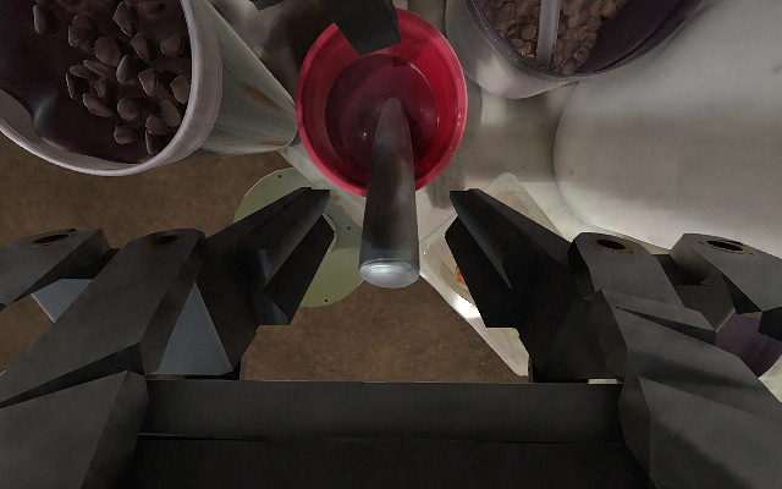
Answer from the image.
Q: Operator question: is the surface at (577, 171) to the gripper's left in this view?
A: Nope
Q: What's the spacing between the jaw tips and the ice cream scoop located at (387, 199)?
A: 0.015 m, roughly.
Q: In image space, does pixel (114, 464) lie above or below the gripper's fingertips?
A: In the picture, pixel (114, 464) is below the gripper's fingertips.
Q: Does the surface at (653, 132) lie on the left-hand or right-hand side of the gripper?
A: Easy: right.
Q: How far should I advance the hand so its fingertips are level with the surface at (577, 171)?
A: 0.106 m from the fingertips.
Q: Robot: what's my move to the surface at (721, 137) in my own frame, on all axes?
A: Shift 0.153 m right, 0.029 m up and 0.020 m forward.
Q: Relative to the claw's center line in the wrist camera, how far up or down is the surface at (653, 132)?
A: Offset is 0.031 m up.
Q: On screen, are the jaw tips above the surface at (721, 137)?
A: Nope.
